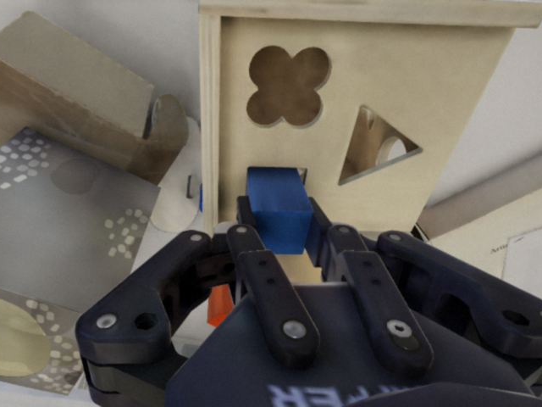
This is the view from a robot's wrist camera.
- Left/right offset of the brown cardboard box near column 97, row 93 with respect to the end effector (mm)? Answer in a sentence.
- Compared with the fingertips, the brown cardboard box near column 97, row 93 sits off to the side by 118 millimeters to the left.
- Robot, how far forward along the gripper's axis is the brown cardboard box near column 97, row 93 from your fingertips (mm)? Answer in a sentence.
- The remaining forward travel before the fingers are even with the brown cardboard box near column 97, row 93 is 91 millimeters.
